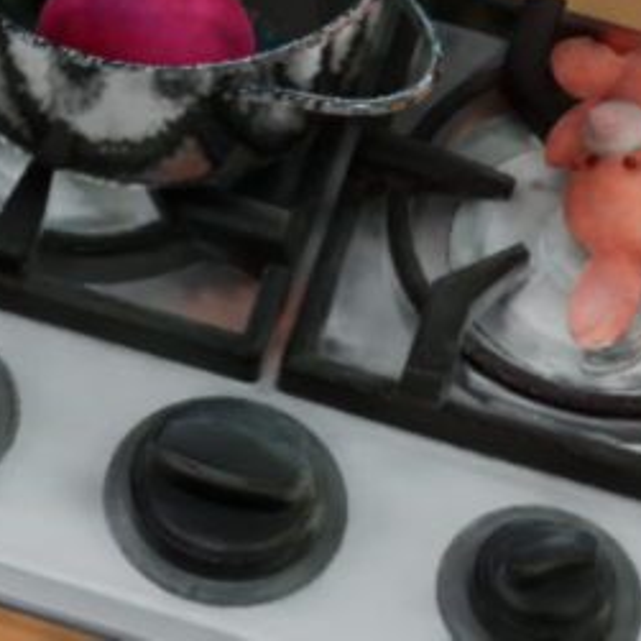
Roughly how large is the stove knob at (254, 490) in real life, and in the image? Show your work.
Actual size: about 4.9 cm
Edge pixels: (128, 490), (326, 490)
Size in pixels = 326 - 128 = 198 px
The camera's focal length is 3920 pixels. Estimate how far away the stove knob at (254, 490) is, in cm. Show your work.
Depth = focal length * actual size / size in pixels = 3920 * 4.9 / 198 = 97.0 cm
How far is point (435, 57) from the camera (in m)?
0.951
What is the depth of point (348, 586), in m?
0.955
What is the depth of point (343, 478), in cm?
97.1
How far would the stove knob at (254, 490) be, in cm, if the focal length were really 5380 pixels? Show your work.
Depth = focal length * actual size / size in pixels = 5380 * 4.9 / 198 = 133.1 cm
